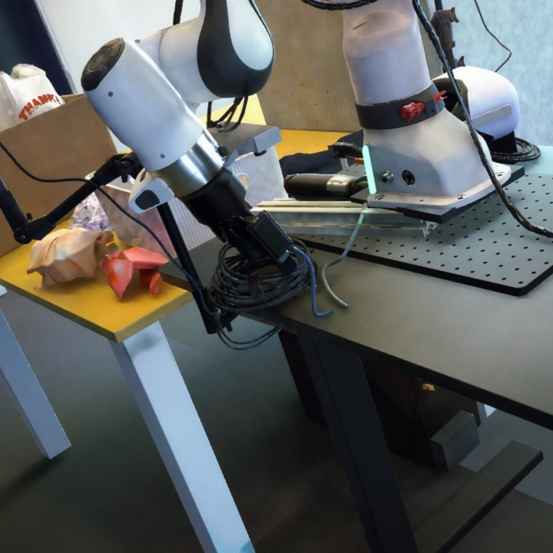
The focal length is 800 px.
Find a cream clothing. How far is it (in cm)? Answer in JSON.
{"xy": [61, 253], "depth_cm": 154.9}
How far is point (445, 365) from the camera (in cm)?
84.7
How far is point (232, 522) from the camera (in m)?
1.64
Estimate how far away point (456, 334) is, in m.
0.90
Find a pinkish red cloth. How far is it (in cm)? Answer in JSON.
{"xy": [114, 266], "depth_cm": 147.8}
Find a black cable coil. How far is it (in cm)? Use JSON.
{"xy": [253, 294], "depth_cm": 106.3}
